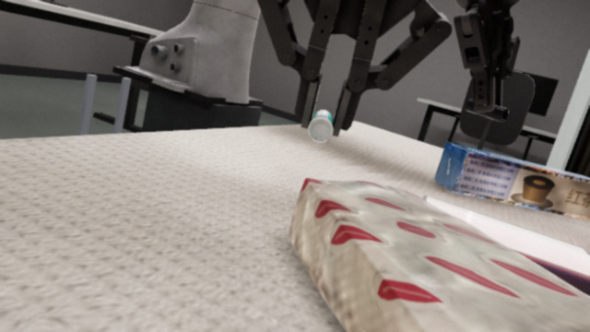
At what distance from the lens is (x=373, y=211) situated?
213 millimetres

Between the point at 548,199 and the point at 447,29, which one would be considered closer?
the point at 447,29

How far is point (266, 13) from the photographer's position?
0.299 meters

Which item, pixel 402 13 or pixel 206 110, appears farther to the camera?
pixel 206 110

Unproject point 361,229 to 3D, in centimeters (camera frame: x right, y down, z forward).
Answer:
(2.8, 2.7, 19.5)

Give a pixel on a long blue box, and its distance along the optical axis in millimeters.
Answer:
(529, 183), 527 millimeters

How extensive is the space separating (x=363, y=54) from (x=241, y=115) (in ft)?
1.672

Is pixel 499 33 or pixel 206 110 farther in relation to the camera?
pixel 206 110

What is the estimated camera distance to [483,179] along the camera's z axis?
514 mm

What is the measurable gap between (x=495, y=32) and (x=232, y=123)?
0.428 metres

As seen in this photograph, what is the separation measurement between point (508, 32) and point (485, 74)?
0.061 meters

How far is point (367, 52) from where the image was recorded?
0.296 metres

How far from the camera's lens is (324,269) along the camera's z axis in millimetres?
201

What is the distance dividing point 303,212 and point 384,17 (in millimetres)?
138

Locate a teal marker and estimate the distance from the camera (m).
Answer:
(315, 128), 0.304 m

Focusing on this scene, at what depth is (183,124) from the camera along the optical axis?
0.748 meters

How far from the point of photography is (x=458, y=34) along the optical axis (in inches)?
19.21

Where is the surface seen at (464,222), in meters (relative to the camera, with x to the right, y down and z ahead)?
(0.082, 0.028, 0.225)

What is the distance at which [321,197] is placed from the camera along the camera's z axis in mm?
229
